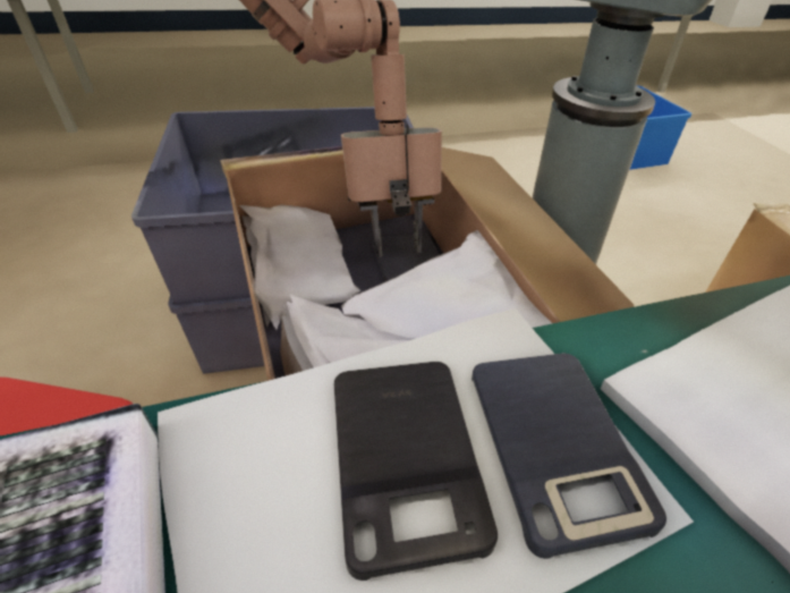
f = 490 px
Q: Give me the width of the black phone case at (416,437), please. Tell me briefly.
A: Looks like 0.121 m.
